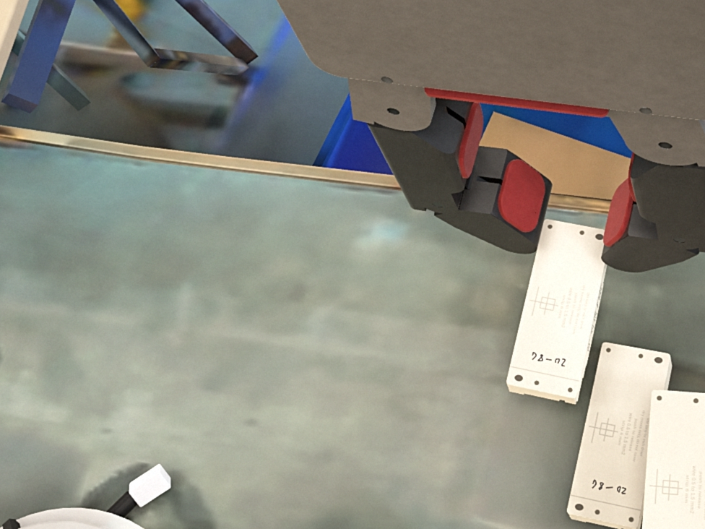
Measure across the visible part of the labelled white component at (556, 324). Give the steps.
Physical size ≈ 9.4 cm
Endpoints: (540, 396), (580, 225)
Size in pixels = √((580 − 540)² + (396 − 225)²) = 176 px
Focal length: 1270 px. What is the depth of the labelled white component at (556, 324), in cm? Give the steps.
Distance = focal length × physical size / size in pixels = 1270 × 9.4 / 176 = 67.8 cm
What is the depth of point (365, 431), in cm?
71.0
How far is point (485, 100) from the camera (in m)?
0.52
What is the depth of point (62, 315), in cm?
78.1
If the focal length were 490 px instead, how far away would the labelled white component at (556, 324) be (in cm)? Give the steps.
Distance = focal length × physical size / size in pixels = 490 × 9.4 / 176 = 26.2 cm
